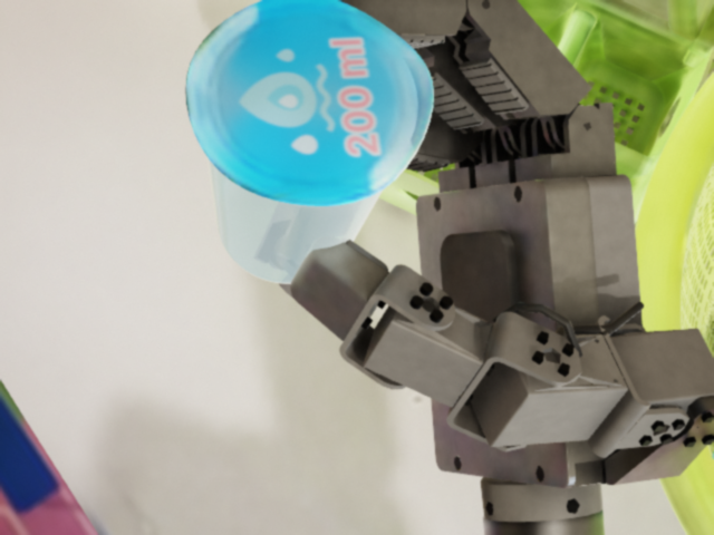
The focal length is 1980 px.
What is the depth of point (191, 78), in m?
0.568
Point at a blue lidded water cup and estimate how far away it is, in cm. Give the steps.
Position in the image: (272, 107)
Edges: (216, 226), (368, 15)
Size in pixels = sqrt((368 - 216)**2 + (226 - 15)**2) = 260 px
Real size ~ 8.1 cm
Depth = focal length * real size / size in pixels = 1980 * 8.1 / 260 = 61.7 cm
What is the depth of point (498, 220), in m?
0.674
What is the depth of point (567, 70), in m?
0.655
